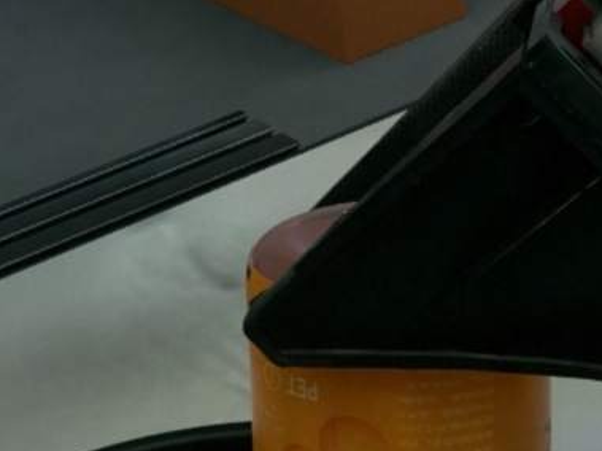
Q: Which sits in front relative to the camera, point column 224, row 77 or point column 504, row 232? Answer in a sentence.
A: Comparing how far point column 224, row 77 and point column 504, row 232 are from the camera, the nearer is point column 504, row 232.
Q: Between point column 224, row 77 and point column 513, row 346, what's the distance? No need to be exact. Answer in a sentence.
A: The actual distance between point column 224, row 77 and point column 513, row 346 is close to 103cm.
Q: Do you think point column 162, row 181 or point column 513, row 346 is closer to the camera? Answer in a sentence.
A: Of point column 162, row 181 and point column 513, row 346, the lower depth value goes to point column 513, row 346.
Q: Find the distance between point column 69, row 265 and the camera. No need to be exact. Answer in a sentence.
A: Point column 69, row 265 appears at a camera distance of 109cm.
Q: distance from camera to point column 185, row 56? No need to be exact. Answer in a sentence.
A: From the look of it, point column 185, row 56 is 143cm from the camera.
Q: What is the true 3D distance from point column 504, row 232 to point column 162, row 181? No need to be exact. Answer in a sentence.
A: A straight line from point column 504, row 232 to point column 162, row 181 would be 83cm long.
